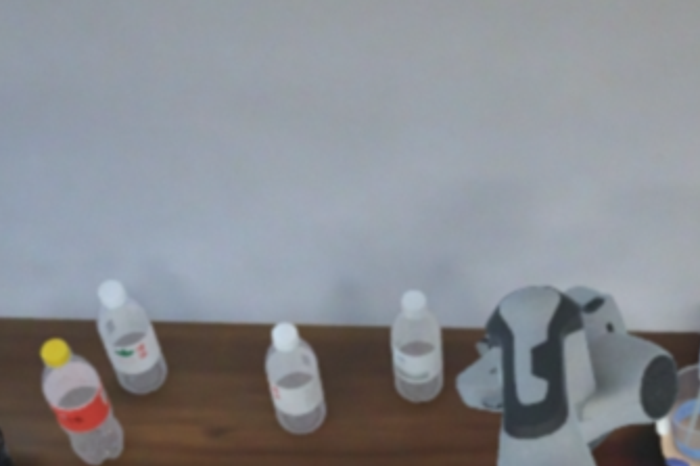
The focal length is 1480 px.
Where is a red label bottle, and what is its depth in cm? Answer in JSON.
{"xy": [92, 410], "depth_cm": 179.5}
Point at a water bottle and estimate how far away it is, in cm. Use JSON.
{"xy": [297, 408], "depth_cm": 188.2}
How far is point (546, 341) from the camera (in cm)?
144.1
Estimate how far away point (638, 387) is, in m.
1.52
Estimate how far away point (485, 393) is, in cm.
165.0
